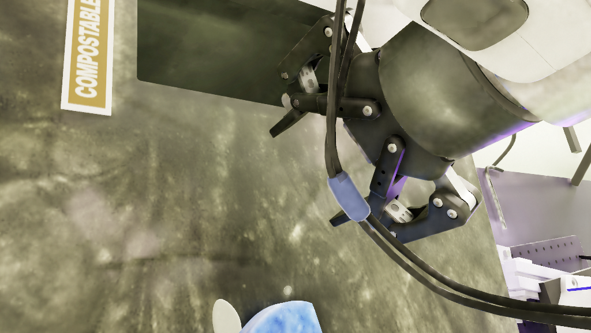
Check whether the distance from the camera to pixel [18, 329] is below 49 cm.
yes
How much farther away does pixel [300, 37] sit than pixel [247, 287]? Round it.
Pixel [300, 37] is 31 cm farther back.
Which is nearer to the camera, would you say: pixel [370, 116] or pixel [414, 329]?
Pixel [370, 116] is closest.
